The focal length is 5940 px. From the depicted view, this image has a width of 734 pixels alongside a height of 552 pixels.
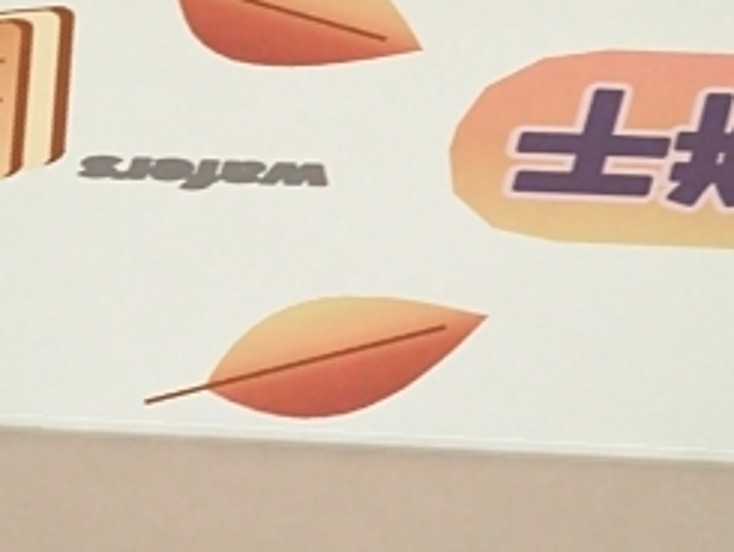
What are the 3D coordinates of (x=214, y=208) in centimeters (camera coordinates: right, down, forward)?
(-1.5, -0.7, 57.9)

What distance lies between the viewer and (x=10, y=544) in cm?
56.6

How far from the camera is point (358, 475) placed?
1.810 ft

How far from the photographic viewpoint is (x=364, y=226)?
57.4 centimetres

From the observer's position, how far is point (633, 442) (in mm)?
544

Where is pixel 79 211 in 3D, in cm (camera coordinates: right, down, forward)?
(-2.8, -0.6, 58.1)

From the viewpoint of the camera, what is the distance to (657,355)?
0.554 meters

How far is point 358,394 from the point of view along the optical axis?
55.4cm

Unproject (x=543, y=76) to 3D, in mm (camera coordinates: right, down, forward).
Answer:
(18, -20, 590)

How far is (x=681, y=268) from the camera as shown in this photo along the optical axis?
564mm

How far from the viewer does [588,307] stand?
1.839ft

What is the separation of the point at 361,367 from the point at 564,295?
2.1cm

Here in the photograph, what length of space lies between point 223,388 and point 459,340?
2.3 centimetres

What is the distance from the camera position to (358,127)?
0.587 metres
